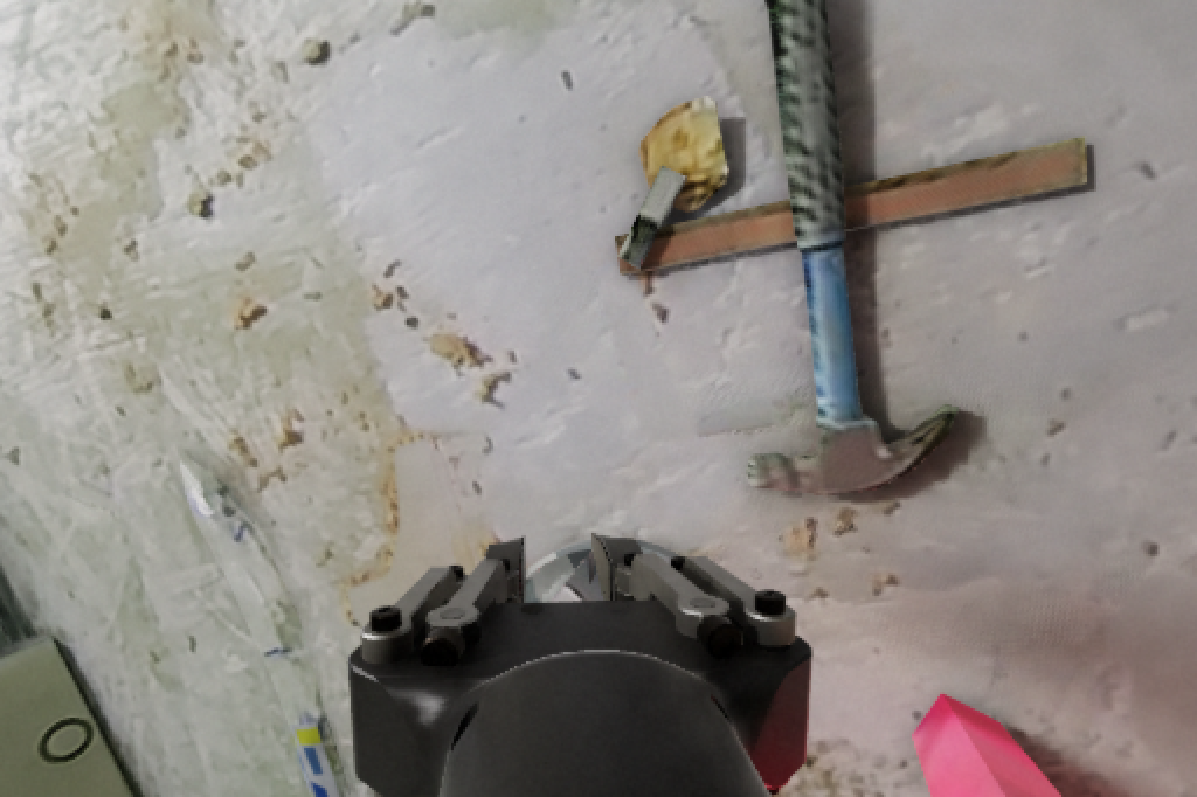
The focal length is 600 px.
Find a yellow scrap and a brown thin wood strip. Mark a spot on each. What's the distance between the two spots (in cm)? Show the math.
Yellow scrap: at (676, 139), depth ≈ 33.9 cm
Brown thin wood strip: at (992, 188), depth ≈ 30.6 cm
Gap across the image ≈ 16.1 cm
Depth gap = 33.9 - 30.6 = 3.3 cm
Straight-line distance = √(gap across the image² + depth gap²) = √(16.1² + 3.3²) = 16.4 cm
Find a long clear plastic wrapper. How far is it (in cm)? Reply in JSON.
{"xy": [232, 543], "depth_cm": 48.2}
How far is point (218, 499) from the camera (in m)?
0.47
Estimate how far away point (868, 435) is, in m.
0.32
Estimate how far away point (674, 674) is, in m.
0.09
